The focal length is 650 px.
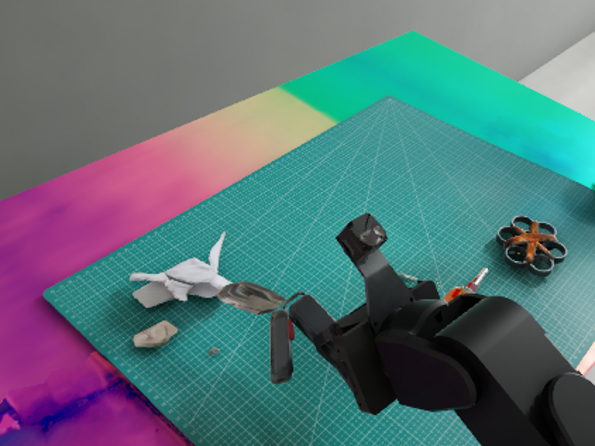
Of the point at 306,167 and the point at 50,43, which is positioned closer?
the point at 306,167

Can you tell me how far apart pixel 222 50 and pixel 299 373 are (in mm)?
865

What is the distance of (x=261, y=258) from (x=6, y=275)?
0.878ft

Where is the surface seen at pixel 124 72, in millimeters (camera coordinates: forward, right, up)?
(1166, -309, 269)

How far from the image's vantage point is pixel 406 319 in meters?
0.454

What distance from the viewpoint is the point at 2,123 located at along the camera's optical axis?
1045 millimetres

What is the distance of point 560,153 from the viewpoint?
926 mm

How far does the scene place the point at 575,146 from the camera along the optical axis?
94.3cm

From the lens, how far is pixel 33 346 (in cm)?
62.9

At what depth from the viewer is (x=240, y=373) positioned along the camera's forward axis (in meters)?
0.616

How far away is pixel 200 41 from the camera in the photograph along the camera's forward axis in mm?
1259

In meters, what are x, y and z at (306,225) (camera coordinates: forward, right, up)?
(0.771, 0.011, -0.002)

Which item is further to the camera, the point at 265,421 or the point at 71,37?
the point at 71,37

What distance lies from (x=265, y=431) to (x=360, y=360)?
5.87 inches

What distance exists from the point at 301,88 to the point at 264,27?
1.378 feet

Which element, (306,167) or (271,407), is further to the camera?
(306,167)

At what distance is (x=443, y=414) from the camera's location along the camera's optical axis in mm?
596
